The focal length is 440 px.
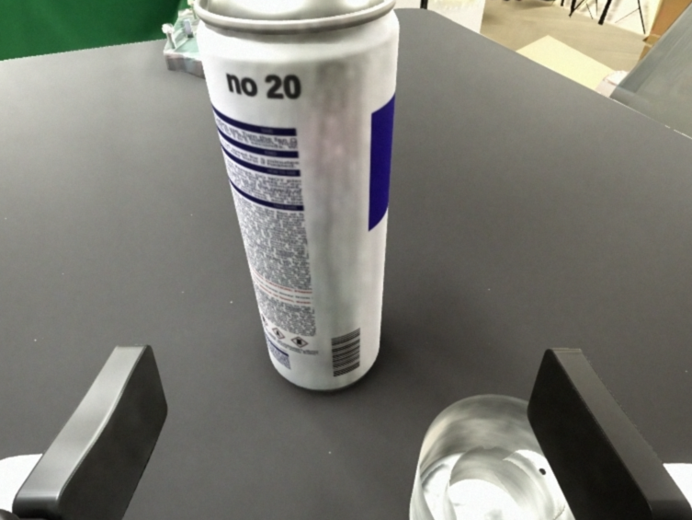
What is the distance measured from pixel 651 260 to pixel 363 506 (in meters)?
0.241

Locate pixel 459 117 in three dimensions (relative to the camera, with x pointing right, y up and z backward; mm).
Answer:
(113, 143, -445)

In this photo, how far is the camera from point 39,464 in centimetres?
6.8

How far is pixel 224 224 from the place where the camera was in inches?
12.73

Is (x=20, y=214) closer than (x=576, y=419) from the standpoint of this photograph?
No

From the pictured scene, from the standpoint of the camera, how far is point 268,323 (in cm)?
19.6

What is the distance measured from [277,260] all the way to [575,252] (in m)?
0.223

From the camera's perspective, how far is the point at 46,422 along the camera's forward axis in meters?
0.210

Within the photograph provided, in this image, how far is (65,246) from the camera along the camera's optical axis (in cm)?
30.8

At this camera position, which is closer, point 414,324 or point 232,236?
point 414,324

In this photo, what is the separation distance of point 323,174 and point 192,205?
23.8cm

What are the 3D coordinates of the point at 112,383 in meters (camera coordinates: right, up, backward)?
(-0.045, -0.024, -0.083)

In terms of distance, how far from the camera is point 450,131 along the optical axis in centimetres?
42.4

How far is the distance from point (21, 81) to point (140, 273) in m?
0.439

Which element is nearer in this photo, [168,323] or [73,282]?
[168,323]

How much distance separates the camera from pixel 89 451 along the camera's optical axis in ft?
0.229

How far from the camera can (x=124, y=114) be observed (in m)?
0.466

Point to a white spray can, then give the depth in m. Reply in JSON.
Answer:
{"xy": [283, 84], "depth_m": 0.114}
